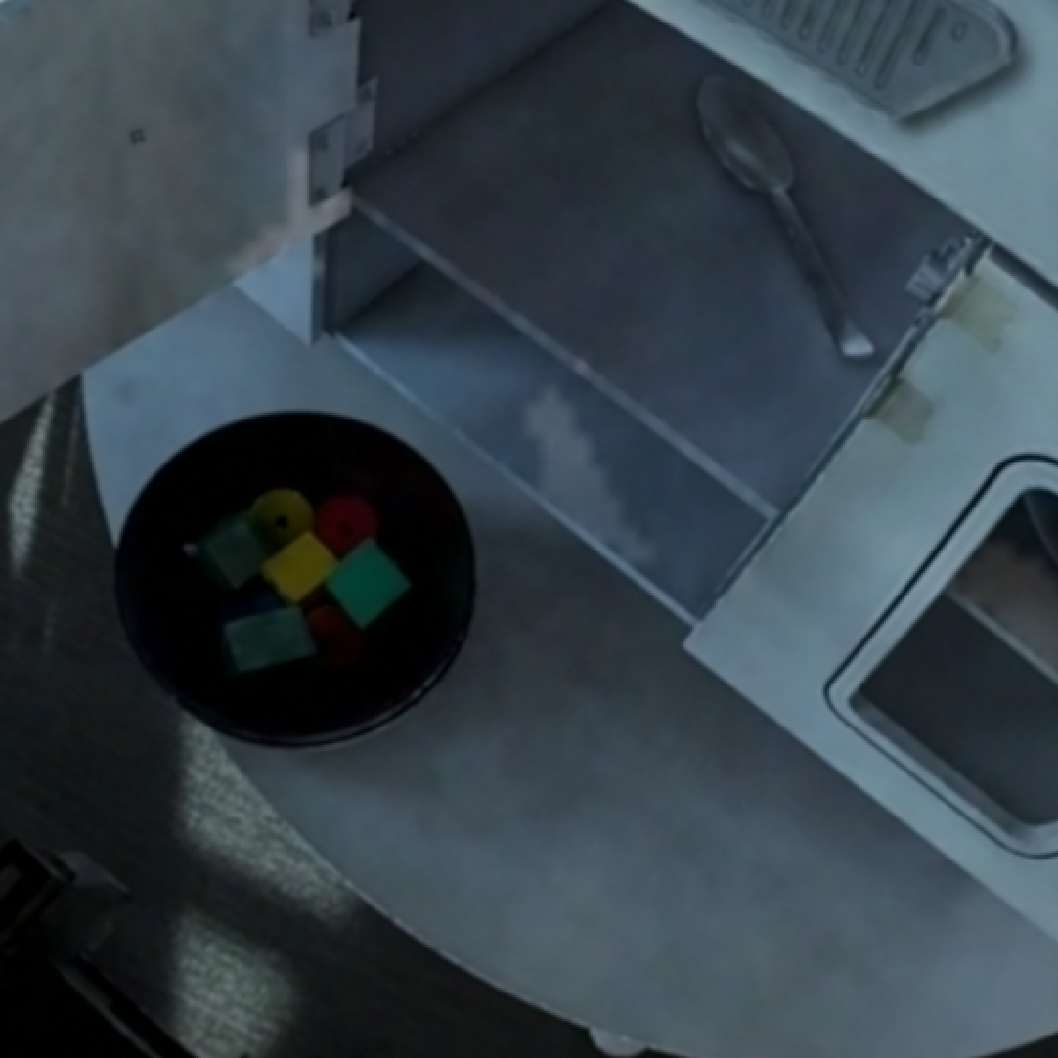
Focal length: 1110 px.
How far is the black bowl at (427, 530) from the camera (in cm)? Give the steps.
Actual span ≈ 16.8 cm
Opposite edges: (172, 696), (418, 450)
Apparent span = √((418 - 172)² + (696 - 450)²) = 348 px
Distance from the camera = focal length × actual span / apparent span = 1110 × 16.8 / 348 = 53.6 cm
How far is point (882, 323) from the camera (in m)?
0.477
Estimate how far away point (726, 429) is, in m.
0.438
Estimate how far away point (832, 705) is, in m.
0.450
